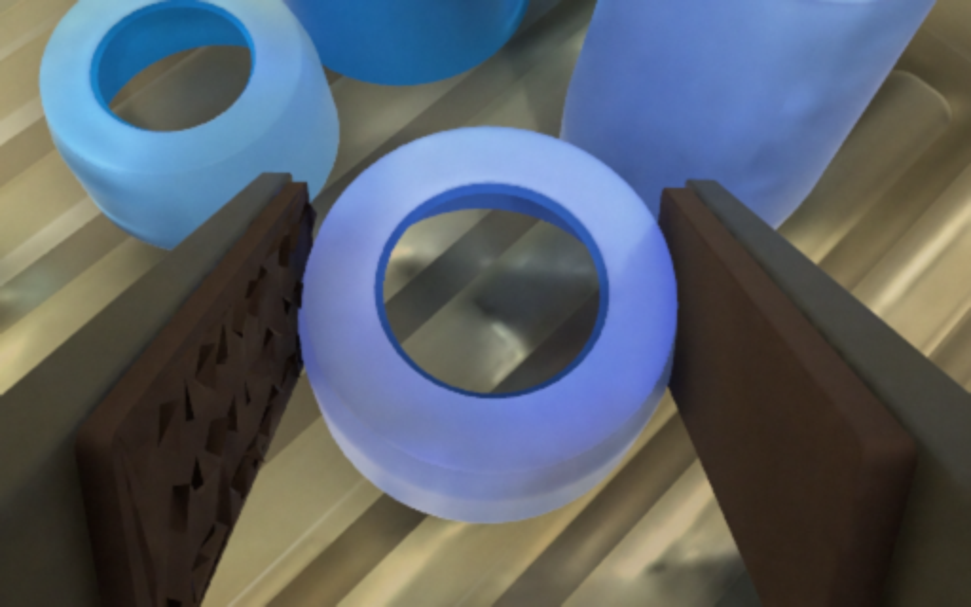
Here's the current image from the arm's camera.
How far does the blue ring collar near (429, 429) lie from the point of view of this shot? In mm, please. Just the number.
78
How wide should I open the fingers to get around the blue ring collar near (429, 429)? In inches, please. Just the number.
1.5
